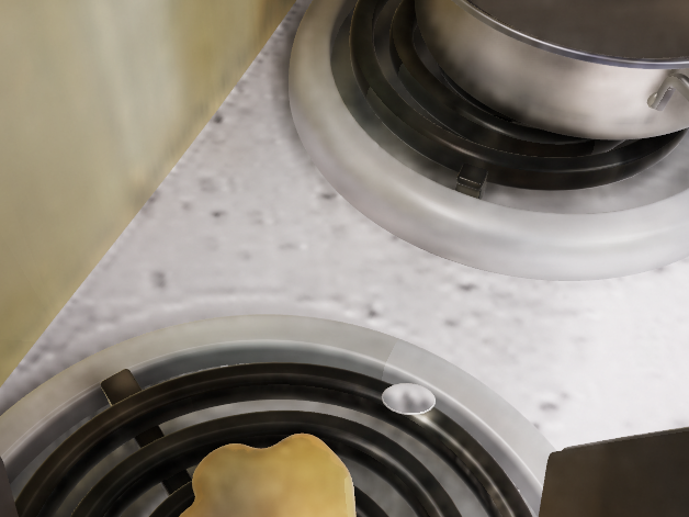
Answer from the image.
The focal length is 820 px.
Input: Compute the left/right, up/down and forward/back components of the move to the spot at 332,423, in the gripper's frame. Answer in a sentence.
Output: Using the gripper's own axes, the move from the fingertips to the spot at 332,423 is 0.4 centimetres to the right, 3.9 centimetres down and 6.1 centimetres forward.
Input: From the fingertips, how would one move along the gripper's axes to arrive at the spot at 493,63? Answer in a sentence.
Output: Move 4.0 centimetres to the right, 1.1 centimetres up and 12.8 centimetres forward.
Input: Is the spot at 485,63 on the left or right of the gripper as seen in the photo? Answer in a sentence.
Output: I'd say right.
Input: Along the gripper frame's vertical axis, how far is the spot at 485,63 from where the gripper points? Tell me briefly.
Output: Roughly 1.1 centimetres up.
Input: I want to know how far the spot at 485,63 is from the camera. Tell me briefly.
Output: Looks like 18.7 centimetres.
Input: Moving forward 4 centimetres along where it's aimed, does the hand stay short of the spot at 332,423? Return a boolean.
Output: true
